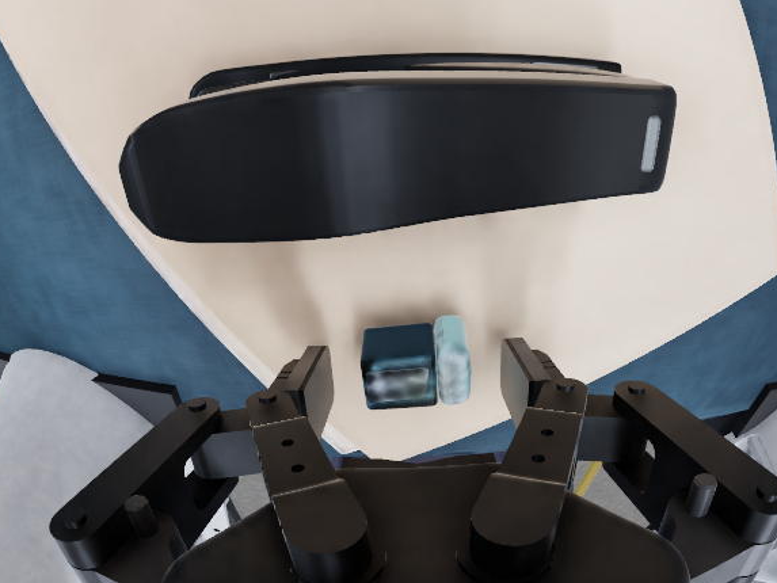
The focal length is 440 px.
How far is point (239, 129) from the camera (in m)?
0.066
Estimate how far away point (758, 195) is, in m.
0.131
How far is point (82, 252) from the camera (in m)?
0.142
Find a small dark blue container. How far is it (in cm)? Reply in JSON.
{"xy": [393, 362], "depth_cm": 13.7}
